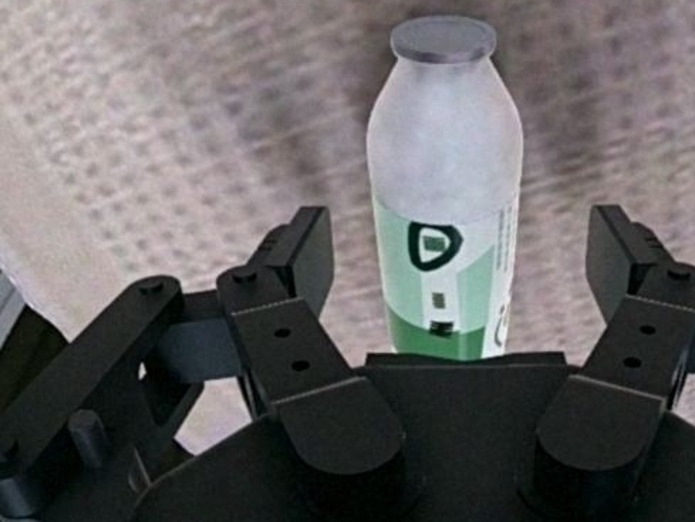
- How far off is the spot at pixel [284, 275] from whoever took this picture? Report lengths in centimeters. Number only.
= 12.2
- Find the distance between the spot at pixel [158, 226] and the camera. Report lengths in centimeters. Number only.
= 19.5
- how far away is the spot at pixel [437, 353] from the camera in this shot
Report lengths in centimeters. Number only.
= 16.1
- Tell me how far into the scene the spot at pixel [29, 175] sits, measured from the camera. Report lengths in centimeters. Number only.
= 18.7
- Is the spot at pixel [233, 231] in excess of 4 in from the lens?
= yes
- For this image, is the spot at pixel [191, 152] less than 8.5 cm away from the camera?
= no
